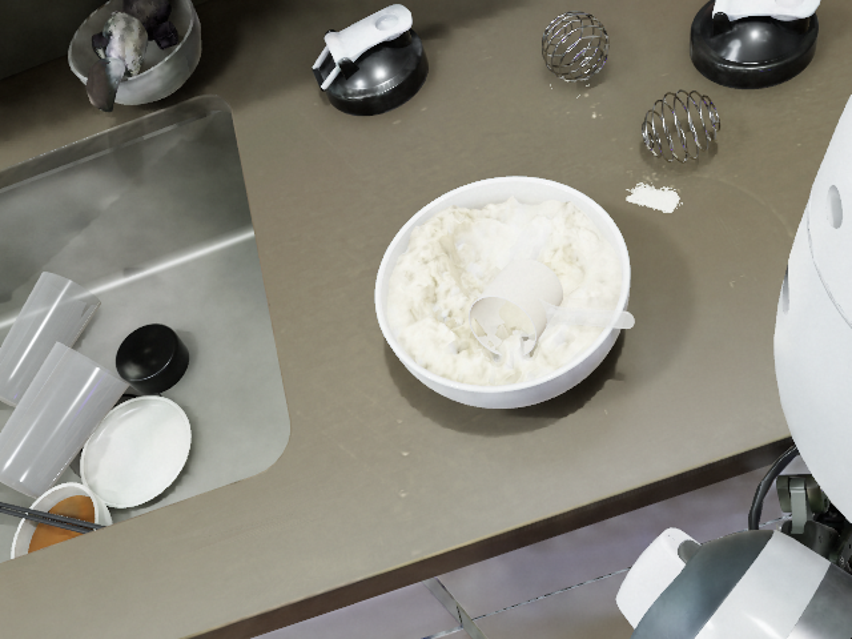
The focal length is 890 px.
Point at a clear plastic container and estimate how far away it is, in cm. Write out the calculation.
Location: (55, 442)
Edge pixels: (15, 489), (94, 361)
Span in pixels = sqrt((94 - 15)^2 + (489 - 361)^2) = 150 px
Real span ≈ 13.6 cm
Distance = focal length * real span / span in pixels = 890 * 13.6 / 150 = 80.7 cm
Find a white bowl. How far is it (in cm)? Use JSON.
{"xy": [598, 352], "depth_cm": 53.6}
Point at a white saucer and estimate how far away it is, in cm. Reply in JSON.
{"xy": [152, 449], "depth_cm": 87.1}
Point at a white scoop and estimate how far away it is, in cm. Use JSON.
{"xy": [523, 292], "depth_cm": 54.5}
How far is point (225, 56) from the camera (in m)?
0.856
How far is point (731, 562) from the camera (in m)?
0.374
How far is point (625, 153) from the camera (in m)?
0.686
